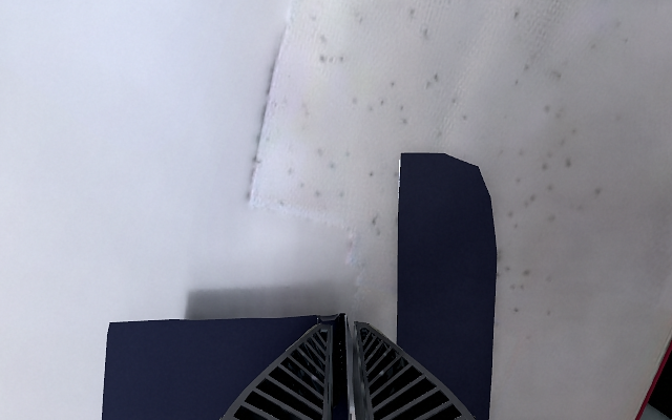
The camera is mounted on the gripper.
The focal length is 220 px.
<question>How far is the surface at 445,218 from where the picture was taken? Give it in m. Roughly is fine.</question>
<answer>0.12 m</answer>
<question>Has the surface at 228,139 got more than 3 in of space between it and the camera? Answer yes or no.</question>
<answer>Yes</answer>
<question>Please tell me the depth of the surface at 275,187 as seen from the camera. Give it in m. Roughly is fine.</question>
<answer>0.12 m</answer>
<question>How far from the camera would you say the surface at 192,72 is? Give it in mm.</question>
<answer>114 mm</answer>
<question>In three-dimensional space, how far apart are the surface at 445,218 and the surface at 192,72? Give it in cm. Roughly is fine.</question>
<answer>16 cm</answer>
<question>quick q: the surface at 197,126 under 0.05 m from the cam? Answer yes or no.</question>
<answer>No</answer>
